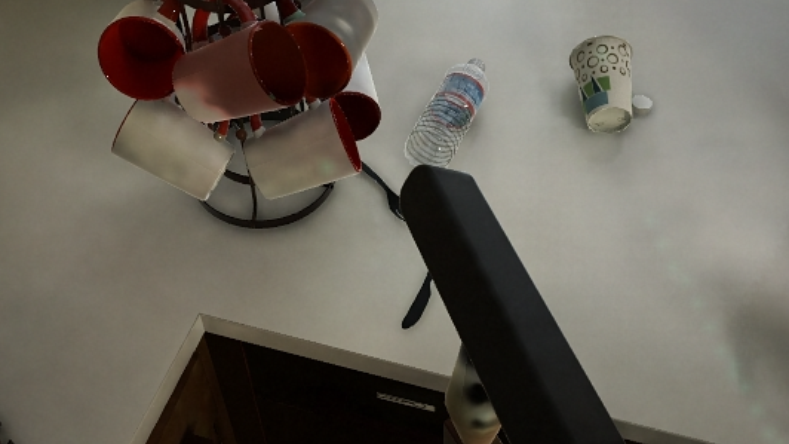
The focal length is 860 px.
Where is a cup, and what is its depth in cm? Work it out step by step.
Location: (599, 55)
Edge pixels: (599, 131), (601, 35)
Size in pixels = sqrt((601 - 599)^2 + (131 - 35)^2) = 96 px
Actual size: about 13.1 cm
Distance = focal length * actual size / size in pixels = 860 * 13.1 / 96 = 117.4 cm
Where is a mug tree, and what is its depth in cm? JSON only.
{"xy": [230, 89], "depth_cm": 82.3}
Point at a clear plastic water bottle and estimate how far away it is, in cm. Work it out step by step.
Location: (472, 86)
Edge pixels: (428, 102), (469, 125)
Size in pixels = sqrt((469 - 428)^2 + (125 - 102)^2) = 47 px
Actual size: about 6.2 cm
Distance = focal length * actual size / size in pixels = 860 * 6.2 / 47 = 113.4 cm
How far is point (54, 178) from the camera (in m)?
1.109
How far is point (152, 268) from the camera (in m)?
1.026
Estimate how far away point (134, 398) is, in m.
0.920
